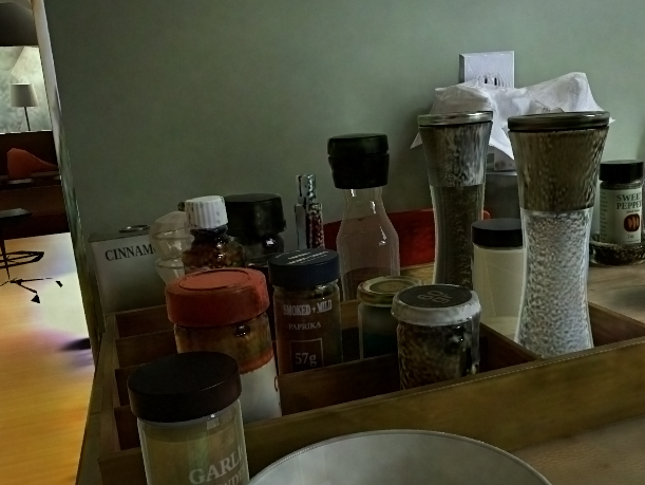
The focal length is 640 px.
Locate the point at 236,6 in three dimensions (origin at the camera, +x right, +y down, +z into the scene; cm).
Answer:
(-8.4, -23.2, 65.0)

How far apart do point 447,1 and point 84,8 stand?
0.37 meters

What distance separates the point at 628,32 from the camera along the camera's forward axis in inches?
30.91

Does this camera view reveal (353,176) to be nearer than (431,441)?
No

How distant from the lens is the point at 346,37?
68.7cm

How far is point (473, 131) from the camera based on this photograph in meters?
0.53

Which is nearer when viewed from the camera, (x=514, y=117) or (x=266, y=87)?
(x=514, y=117)

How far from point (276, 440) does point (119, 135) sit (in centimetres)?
40.4

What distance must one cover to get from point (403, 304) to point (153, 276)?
28.6 centimetres

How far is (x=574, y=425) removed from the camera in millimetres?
401

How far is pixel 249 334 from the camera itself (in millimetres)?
342

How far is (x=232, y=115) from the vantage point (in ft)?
2.19

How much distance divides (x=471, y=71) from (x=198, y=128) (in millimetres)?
310

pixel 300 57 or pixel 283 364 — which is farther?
pixel 300 57

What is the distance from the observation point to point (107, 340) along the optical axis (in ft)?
1.62

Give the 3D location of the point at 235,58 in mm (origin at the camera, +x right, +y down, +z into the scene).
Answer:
(-87, -184, 659)

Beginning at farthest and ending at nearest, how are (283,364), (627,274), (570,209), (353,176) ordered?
(627,274)
(353,176)
(283,364)
(570,209)

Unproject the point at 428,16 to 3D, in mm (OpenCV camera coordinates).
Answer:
(115, -246, 708)

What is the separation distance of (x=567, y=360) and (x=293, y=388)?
0.17 m

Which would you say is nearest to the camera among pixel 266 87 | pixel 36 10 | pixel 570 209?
pixel 570 209

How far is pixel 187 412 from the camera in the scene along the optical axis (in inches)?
10.45

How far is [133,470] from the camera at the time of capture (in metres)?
0.32

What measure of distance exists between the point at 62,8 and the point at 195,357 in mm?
444
